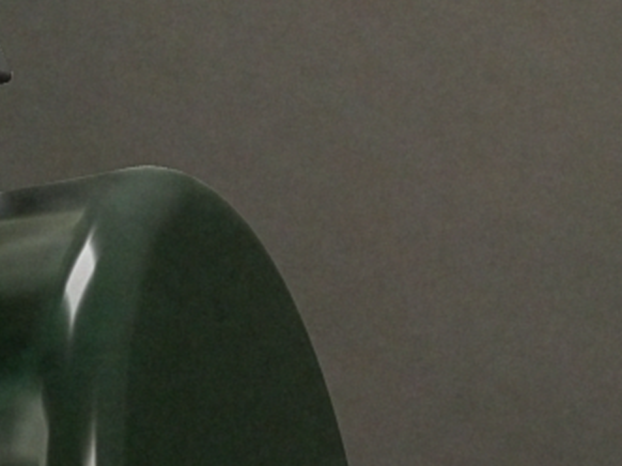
Could you check which is nearer to the camera, the point at (94, 271) or the point at (237, 162)? Use a full sentence.
Measured from the camera, the closer of the point at (94, 271) and the point at (237, 162) is the point at (94, 271).
What's the distance to the point at (81, 331) from the camera position? Use a full sentence.
From where the picture was taken, the point at (81, 331) is about 1.4 feet away.
Distance of the point at (463, 235) from the lens? Use a full sentence.
From the lens, the point at (463, 235) is about 4.1 feet away.
